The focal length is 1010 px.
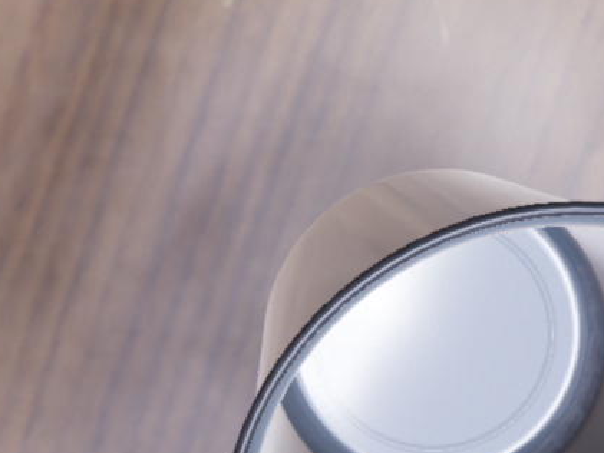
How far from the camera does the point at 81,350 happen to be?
205 millimetres

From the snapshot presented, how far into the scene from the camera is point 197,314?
0.204m

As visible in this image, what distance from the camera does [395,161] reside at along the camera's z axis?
0.660 feet

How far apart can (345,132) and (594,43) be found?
0.052 m

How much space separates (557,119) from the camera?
0.659 feet

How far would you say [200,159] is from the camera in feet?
0.656

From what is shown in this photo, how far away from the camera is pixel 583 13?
198 millimetres

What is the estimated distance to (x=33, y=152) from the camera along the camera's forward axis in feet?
0.652

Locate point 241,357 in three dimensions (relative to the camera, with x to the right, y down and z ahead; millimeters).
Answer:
(-12, 27, 206)

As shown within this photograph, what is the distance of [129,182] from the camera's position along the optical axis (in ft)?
0.657

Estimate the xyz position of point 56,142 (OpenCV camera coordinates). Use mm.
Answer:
(-49, -17, 199)

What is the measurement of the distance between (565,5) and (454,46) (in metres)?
0.023

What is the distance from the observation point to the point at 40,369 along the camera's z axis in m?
0.205

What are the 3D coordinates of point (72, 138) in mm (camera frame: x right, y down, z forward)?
(-46, -18, 199)
